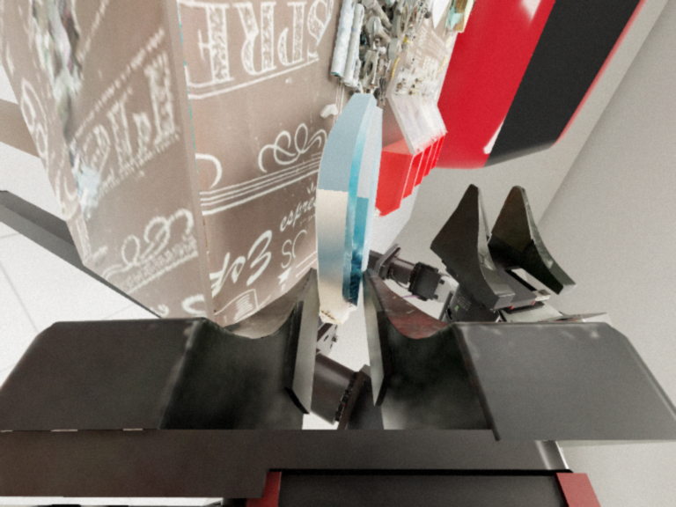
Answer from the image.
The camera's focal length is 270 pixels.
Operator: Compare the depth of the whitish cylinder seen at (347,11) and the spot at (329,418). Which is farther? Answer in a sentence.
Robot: When the whitish cylinder seen at (347,11) and the spot at (329,418) are compared by camera distance, the farther is the spot at (329,418).
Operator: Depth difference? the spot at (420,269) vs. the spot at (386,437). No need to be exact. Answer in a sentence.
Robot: Along the optical axis, the spot at (420,269) is offset behind the spot at (386,437) by 26 inches.
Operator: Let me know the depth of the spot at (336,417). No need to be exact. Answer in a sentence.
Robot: The z-distance from the camera to the spot at (336,417) is 12 inches.
